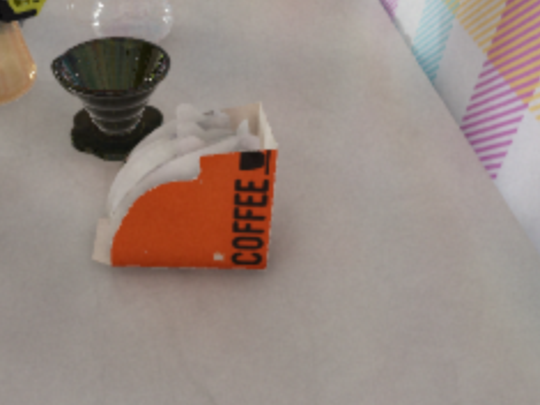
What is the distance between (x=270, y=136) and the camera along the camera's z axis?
0.40m

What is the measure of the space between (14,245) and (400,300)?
0.29 metres

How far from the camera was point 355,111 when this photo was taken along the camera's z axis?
0.63 m

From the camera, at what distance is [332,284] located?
0.46m

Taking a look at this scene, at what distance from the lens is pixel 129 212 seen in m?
0.40

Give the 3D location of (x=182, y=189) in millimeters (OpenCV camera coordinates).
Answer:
(-66, -11, 396)

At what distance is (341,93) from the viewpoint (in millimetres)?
655

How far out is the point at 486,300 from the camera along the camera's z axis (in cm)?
46.4

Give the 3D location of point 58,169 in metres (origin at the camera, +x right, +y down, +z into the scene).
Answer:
(-0.202, -0.032, 0.508)

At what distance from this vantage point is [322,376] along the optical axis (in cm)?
39.9

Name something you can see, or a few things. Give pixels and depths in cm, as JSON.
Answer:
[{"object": "dark green dripper", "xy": [113, 65], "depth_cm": 54.0}, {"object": "orange pitcher", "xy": [1, 65], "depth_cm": 53.6}]

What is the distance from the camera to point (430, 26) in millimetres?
707

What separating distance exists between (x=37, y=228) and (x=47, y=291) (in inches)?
2.57

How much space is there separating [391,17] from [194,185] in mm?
554
